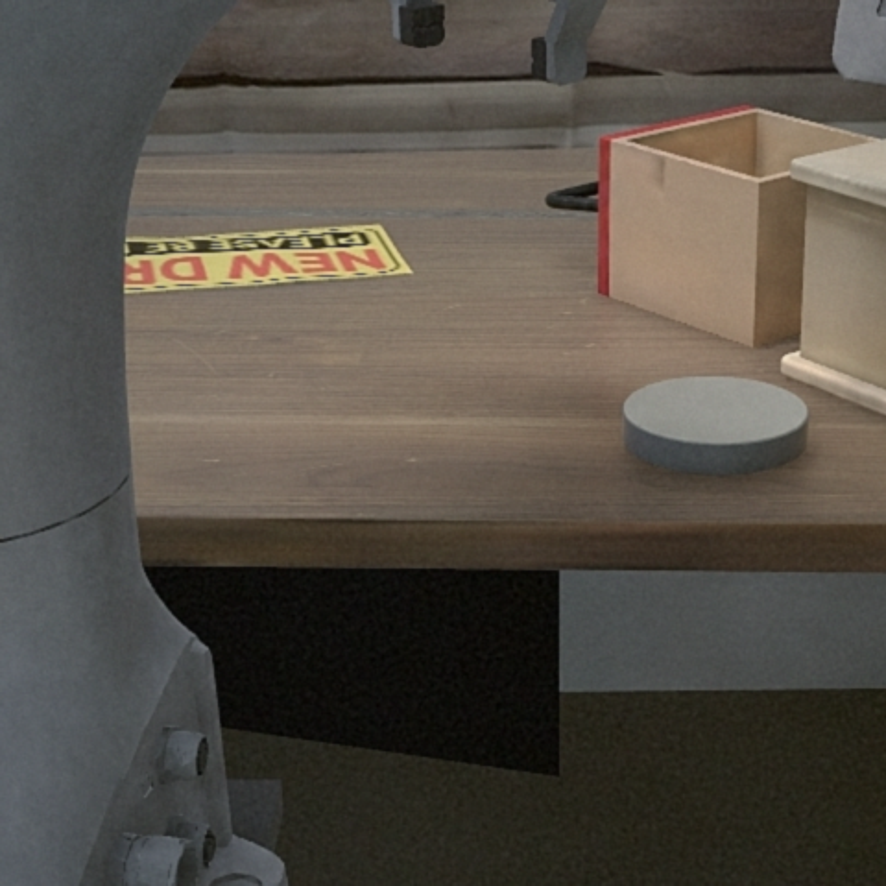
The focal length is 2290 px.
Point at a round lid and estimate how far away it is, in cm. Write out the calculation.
Position in the image: (765, 414)
Edges: (622, 425), (808, 425)
Size in pixels = 808 − 622 = 186 px
True size ≈ 8.5 cm
Distance from the camera = focal length × true size ÷ size in pixels = 2290 × 8.5 ÷ 186 = 104.7 cm
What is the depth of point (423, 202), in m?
1.45
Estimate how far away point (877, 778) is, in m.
2.50
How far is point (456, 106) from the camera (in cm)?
154.3
